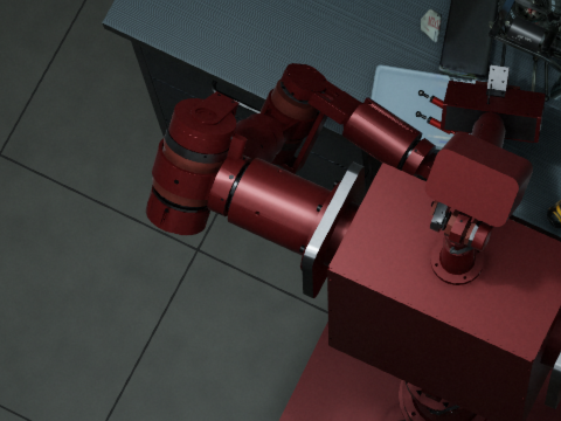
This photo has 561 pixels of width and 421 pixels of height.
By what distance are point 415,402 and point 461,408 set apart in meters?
0.164

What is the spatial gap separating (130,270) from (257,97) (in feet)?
2.572

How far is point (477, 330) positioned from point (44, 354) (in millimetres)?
1547

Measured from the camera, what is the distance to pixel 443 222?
137.80 inches

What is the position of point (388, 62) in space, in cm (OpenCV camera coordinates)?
(16.3, -22.2, 430.4)

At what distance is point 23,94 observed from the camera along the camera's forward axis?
5.116 metres

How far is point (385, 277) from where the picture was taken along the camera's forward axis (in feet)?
11.834

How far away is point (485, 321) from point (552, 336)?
103mm

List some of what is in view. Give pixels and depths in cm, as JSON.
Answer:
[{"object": "white paper scrap", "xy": [430, 25], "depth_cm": 431.3}]

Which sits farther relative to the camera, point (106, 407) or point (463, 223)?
point (106, 407)

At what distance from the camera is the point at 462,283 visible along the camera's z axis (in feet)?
11.800

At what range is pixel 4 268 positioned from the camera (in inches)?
197.86

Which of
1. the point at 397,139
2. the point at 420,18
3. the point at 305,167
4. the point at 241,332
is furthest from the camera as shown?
the point at 241,332

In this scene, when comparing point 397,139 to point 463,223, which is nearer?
point 463,223

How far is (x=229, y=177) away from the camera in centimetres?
371.8

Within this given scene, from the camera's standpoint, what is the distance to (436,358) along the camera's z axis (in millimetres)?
3723

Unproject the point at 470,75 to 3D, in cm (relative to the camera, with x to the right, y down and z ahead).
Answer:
(28.4, -20.2, 427.3)

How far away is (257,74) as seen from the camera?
4313mm
